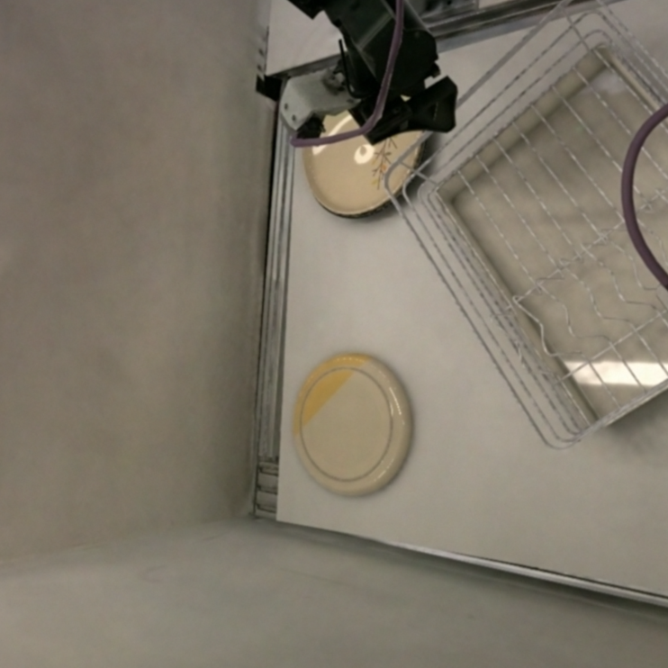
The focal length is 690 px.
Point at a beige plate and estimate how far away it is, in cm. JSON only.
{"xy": [370, 430], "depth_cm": 99.9}
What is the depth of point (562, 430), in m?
0.86
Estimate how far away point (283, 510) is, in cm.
110.4
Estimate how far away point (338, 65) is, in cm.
70.4
